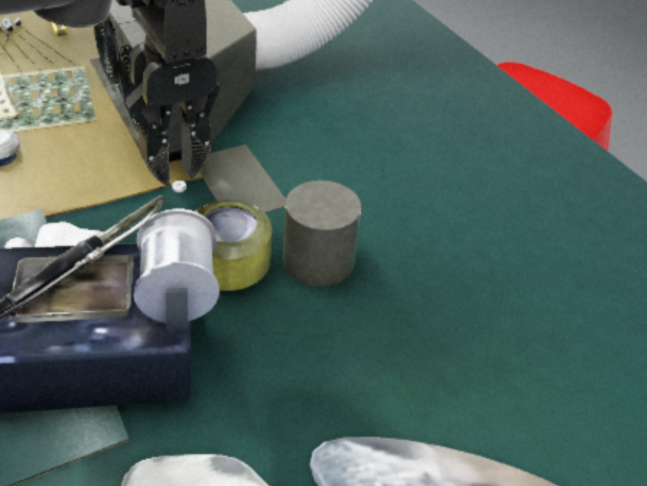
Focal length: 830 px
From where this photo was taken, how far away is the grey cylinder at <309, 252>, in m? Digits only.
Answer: 0.851
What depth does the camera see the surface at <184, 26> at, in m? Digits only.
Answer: 0.756
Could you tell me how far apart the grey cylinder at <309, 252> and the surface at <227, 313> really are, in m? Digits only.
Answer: 0.102
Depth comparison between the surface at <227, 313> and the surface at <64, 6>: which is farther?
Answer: surface at <227, 313>
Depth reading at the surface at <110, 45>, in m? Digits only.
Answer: 1.062
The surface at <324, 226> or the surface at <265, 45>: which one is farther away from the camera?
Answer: surface at <265, 45>
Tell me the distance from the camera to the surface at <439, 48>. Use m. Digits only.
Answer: 1.276
